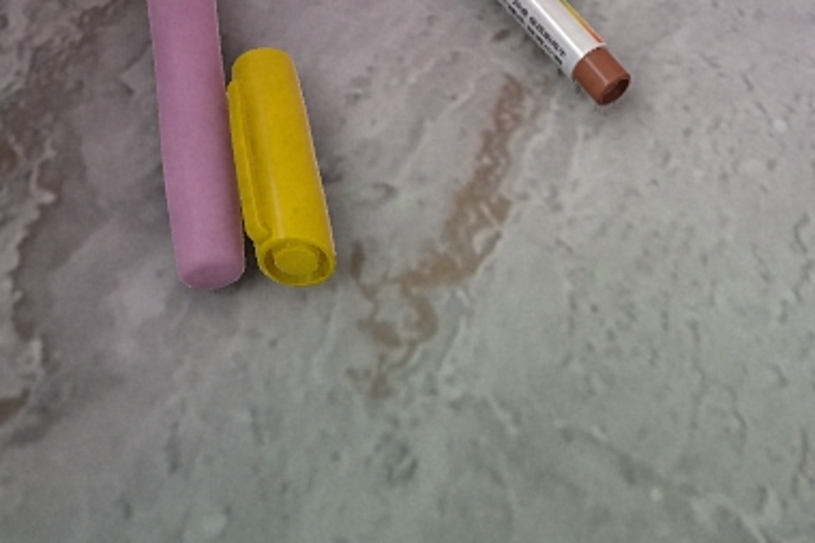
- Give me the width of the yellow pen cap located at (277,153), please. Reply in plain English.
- Something like 1.3 cm.
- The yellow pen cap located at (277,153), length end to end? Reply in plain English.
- Maybe 4.2 cm.
